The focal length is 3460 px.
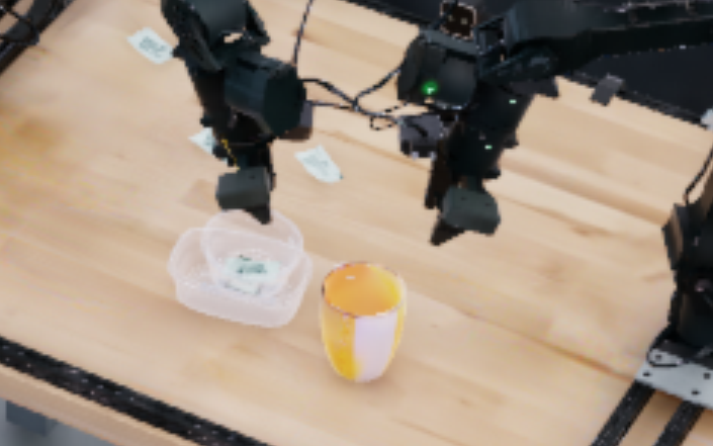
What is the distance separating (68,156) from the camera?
12.624ft

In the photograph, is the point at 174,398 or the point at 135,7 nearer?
the point at 174,398

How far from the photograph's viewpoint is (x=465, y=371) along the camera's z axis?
3.615 meters

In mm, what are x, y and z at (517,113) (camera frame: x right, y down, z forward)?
(157, -107, 3379)

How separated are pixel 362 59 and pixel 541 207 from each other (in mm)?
321

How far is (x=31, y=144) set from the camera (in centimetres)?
386.0

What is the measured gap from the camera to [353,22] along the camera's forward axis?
4058mm

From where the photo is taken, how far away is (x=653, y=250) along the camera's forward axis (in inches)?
148.70

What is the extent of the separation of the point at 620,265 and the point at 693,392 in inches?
9.12

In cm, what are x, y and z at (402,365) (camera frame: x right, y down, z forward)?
(4.8, 14.9, 361.7)

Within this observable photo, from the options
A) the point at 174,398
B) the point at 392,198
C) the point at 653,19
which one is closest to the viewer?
the point at 653,19

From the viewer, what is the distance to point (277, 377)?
11.789 ft

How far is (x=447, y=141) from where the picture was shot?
3.427 metres

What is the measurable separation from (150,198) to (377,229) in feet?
0.830

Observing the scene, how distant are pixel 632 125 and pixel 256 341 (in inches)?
22.39

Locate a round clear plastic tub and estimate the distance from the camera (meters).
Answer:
(213, 241), 3.657 meters

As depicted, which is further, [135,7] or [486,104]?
[135,7]

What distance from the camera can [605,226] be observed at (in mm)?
3804
